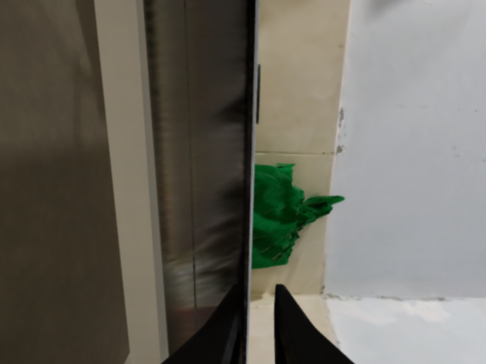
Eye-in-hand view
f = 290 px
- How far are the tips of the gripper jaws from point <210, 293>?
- ~4.9 cm
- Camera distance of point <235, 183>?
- ~13.5 cm
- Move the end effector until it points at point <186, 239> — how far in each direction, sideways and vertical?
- 3.5 cm left, then 0.3 cm up
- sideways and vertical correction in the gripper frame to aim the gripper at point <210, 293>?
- 2.5 cm left, then 2.7 cm down
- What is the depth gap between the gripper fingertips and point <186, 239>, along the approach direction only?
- ~3.6 cm
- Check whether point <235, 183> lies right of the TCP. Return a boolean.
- false
